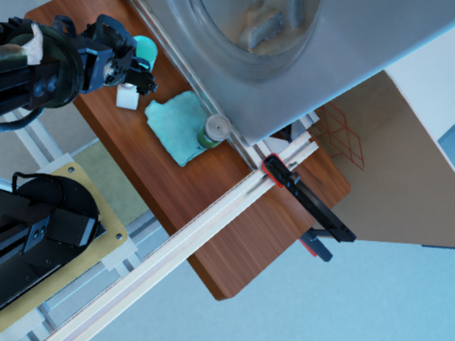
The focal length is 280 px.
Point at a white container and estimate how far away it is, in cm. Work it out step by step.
Pixel: (129, 101)
Edges: (116, 96), (137, 98)
Size in the image = √((137 − 116)² + (98 − 96)²) = 21 px
True size ≈ 3.4 cm
Distance from the camera = focal length × true size ÷ size in the image = 280 × 3.4 ÷ 21 = 45.3 cm
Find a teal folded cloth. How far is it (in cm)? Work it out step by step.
Pixel: (187, 115)
Edges: (166, 102), (202, 152)
Size in the image = √((202 − 166)² + (152 − 102)²) = 62 px
True size ≈ 11.0 cm
Distance from the camera = focal length × true size ÷ size in the image = 280 × 11.0 ÷ 62 = 49.7 cm
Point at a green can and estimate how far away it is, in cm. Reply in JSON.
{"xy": [215, 123], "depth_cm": 45.6}
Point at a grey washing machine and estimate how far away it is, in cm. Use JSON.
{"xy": [334, 62], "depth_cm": 27.0}
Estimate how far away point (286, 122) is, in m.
0.377
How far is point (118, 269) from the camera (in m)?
0.421
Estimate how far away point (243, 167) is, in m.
0.530
